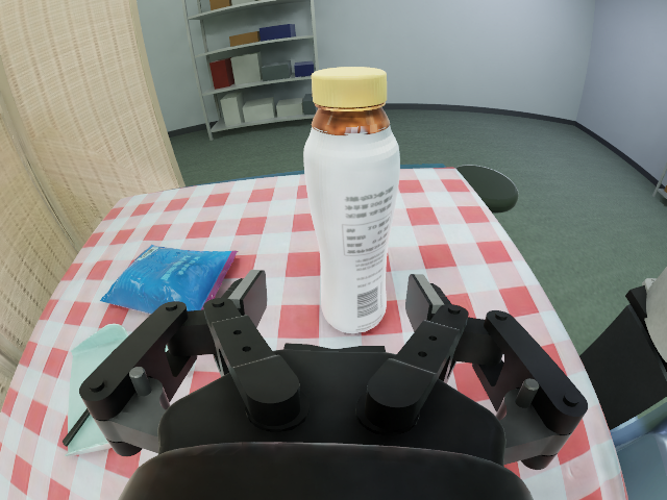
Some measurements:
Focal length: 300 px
Point (109, 340) and the white bottle @ (366, 197) sit about 12.5 in from each other.
The camera sees point (54, 108) at a depth of 18.3 in.
The range from the camera to point (149, 221) is 17.1 in.
Seen from the camera, of point (552, 497) and point (109, 340) the further one is point (109, 340).
From the lens, the white bottle @ (366, 197) is about 6.6 in away.
From the lens, point (514, 277) is about 12.1 in away.
Point (448, 248) has a depth from the camera of 13.8 in.
The vector from point (54, 108) to point (189, 323) has a length of 34.2 in.
